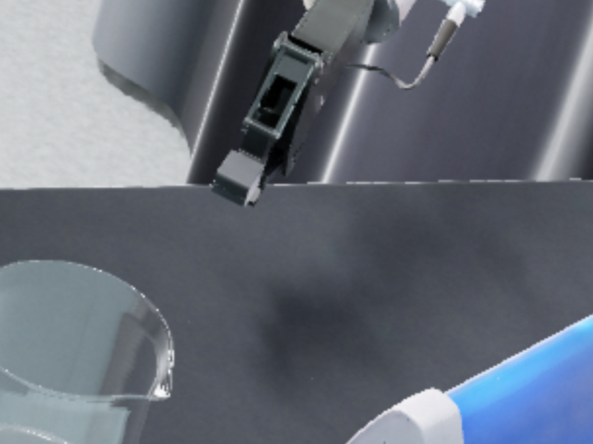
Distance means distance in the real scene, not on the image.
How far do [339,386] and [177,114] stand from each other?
1520mm

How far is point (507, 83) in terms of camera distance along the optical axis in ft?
7.161

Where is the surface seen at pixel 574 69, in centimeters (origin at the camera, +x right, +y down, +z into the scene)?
(22.2, -12.2, 211.2)

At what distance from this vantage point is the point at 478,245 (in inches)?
59.00

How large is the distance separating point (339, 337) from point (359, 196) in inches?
5.44

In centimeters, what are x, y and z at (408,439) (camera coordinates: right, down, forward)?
(3.8, 7.4, 89.7)

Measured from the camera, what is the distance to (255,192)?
1.328 meters

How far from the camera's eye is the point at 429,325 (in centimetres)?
142.2

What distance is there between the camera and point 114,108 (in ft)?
9.482

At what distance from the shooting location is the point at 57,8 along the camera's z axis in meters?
3.027

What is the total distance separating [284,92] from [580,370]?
14.68 inches

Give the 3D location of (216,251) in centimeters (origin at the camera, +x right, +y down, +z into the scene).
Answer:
(-4.4, 1.6, 142.3)

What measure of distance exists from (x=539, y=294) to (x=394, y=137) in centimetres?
83.1

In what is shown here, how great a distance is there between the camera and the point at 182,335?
1.354m

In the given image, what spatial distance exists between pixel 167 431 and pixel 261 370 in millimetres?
80

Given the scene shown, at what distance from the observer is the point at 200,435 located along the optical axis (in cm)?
129.3

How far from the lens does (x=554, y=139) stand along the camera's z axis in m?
2.127
